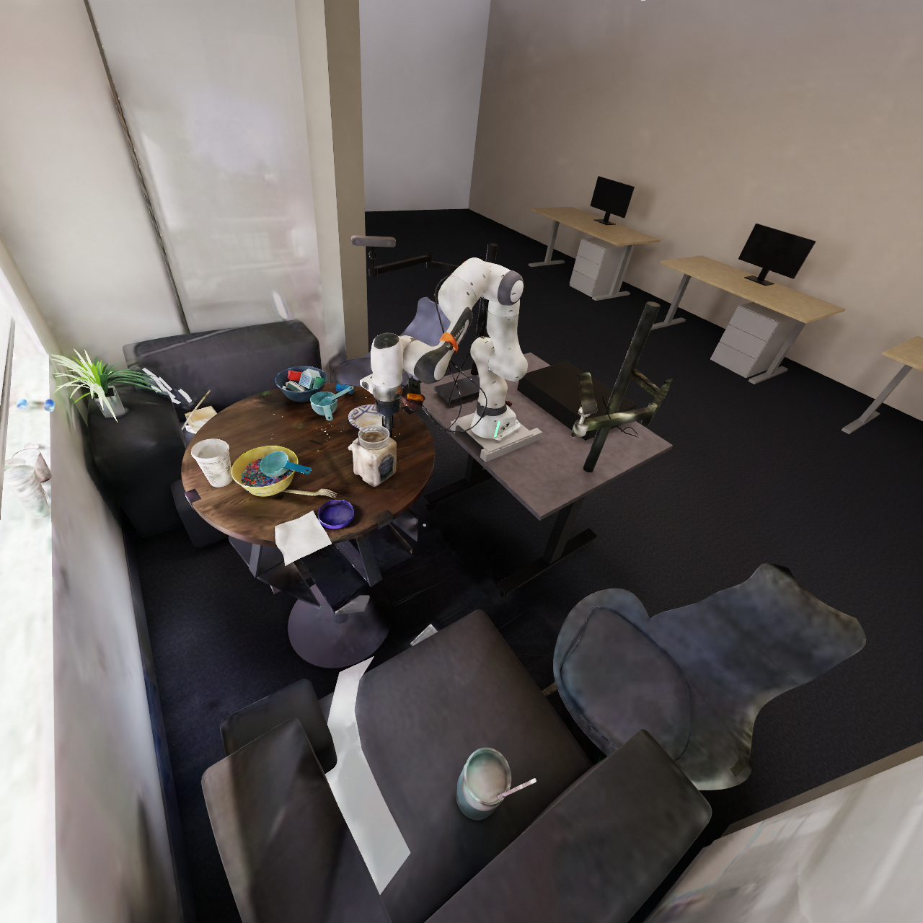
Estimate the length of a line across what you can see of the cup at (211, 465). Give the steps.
Physical size ≈ 13.4 cm
Edges: (208, 439), (214, 486)
Size in the image = √((214 - 208)² + (486 - 439)²) = 47 px
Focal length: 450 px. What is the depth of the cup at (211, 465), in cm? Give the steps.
Distance from the camera = focal length × physical size / size in the image = 450 × 13.4 / 47 = 128.3 cm
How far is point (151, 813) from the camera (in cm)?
132.6
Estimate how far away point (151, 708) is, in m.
1.655
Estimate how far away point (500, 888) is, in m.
0.943
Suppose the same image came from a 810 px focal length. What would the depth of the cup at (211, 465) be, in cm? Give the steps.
Distance from the camera = focal length × physical size / size in the image = 810 × 13.4 / 47 = 230.9 cm
